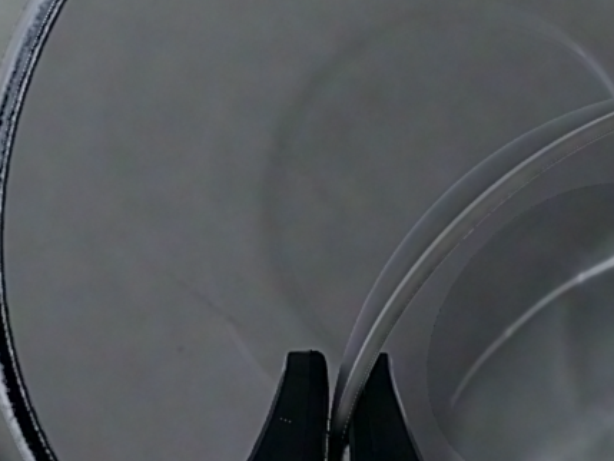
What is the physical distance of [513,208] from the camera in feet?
0.49

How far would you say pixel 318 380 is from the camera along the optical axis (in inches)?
4.71

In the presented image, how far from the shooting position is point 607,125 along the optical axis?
0.10m

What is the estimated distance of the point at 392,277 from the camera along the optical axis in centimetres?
11.4
